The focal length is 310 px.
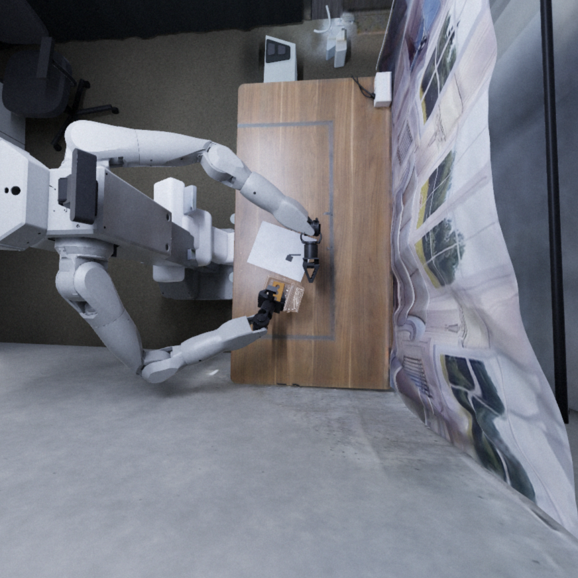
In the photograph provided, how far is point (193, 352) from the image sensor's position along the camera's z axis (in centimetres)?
113.4

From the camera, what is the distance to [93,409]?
1.053 metres

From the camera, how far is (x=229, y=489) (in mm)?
639

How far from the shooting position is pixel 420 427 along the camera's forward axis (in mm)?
1023

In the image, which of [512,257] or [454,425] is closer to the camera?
[454,425]

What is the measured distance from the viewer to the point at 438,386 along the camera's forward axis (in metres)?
0.938

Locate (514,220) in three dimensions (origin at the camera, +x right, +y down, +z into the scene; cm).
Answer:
(116.1, -35.7, 165.4)

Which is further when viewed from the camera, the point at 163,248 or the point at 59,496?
the point at 163,248

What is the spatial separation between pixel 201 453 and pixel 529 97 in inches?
83.08

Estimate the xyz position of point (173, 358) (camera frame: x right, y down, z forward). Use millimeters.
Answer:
(-434, 262, 1124)

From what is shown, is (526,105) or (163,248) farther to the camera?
(526,105)

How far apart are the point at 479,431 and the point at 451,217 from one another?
53.0 centimetres

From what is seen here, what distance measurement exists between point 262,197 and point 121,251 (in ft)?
1.819

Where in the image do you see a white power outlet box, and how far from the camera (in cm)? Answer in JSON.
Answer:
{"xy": [382, 87], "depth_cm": 143.2}

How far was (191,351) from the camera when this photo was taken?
113.4cm

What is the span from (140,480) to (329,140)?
1500 mm

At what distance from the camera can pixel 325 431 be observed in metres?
0.955

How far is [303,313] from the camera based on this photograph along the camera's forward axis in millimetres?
1452
